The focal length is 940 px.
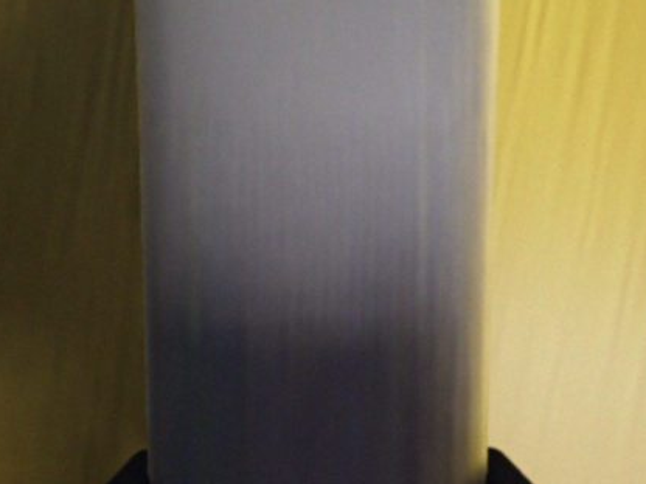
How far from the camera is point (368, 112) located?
8.7 cm

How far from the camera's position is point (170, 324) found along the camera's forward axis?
0.091 m

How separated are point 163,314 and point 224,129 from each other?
0.062 feet

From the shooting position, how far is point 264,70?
86 millimetres

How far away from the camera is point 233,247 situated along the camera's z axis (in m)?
0.088

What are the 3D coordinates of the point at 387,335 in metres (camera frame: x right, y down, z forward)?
(0.006, 0.009, 0.089)

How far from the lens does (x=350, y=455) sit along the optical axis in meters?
0.090

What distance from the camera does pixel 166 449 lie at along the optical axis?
0.092m

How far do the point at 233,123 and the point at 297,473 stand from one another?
34 mm

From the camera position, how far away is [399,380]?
0.294 ft

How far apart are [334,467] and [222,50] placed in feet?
0.133

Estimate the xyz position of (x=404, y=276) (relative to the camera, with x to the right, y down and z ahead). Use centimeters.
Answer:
(0.8, 0.3, 8.9)

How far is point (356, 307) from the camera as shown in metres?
0.088

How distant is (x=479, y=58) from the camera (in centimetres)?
8.9

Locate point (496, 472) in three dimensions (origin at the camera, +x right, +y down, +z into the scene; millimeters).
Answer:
(18, 24, 97)

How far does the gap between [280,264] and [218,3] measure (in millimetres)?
24

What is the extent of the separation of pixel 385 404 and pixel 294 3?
0.125 feet
